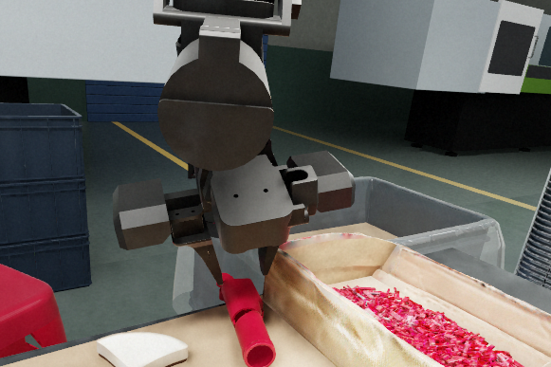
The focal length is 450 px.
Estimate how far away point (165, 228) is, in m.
0.327
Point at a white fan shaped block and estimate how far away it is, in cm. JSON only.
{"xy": [148, 349], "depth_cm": 35.2}
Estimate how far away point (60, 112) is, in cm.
202.1
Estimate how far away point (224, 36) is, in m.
0.203
